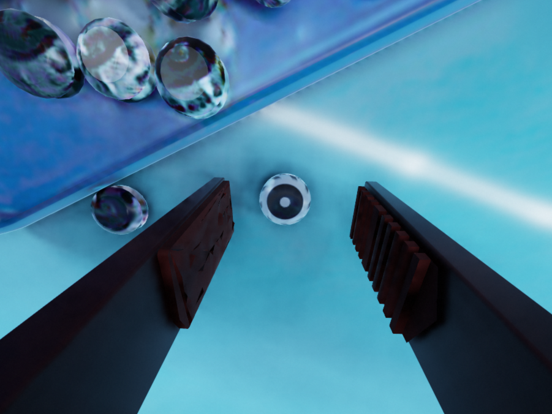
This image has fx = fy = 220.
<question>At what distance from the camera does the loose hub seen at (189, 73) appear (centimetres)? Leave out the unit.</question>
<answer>6.8</answer>
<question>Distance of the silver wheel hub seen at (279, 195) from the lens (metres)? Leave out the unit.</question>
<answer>0.092</answer>
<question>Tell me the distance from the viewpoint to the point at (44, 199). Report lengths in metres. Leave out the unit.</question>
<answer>0.094</answer>
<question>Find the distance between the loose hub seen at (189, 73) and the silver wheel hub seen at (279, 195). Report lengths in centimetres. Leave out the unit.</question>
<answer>5.1</answer>
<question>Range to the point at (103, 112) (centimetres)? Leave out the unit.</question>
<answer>8.5</answer>
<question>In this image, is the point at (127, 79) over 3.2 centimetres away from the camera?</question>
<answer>Yes</answer>
